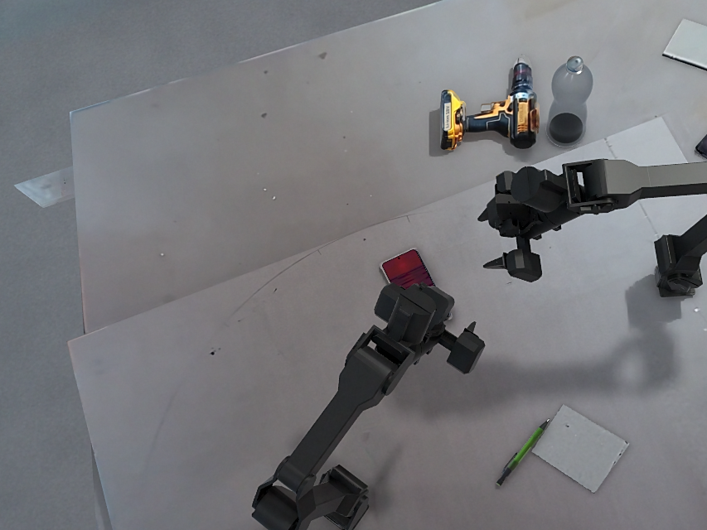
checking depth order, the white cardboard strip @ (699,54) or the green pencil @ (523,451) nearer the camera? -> green pencil
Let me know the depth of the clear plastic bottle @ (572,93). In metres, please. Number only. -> 1.79
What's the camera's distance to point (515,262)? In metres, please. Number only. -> 1.49
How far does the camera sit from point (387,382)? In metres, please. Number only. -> 1.32
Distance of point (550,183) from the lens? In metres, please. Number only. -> 1.39
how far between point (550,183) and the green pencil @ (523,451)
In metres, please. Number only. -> 0.55
